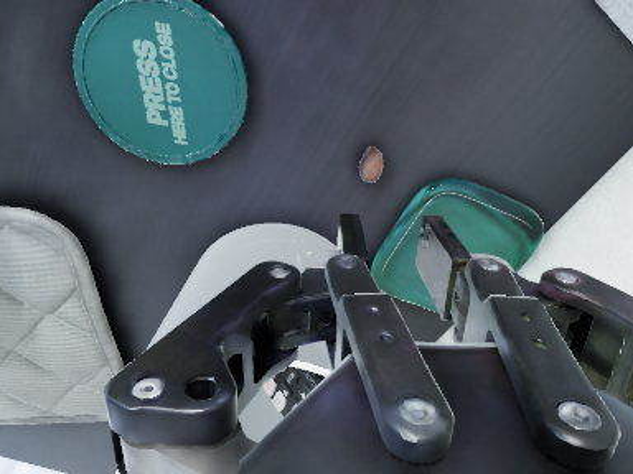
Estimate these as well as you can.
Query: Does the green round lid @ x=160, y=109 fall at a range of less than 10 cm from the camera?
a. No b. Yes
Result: a.
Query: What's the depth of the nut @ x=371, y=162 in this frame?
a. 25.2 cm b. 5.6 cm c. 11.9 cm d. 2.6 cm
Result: a.
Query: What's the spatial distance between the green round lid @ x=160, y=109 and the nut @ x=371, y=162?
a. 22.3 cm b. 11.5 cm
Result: b.
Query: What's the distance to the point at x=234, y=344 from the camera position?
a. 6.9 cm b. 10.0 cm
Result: b.
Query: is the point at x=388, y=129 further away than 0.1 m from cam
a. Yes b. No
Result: a.
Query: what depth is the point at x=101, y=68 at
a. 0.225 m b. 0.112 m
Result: a.
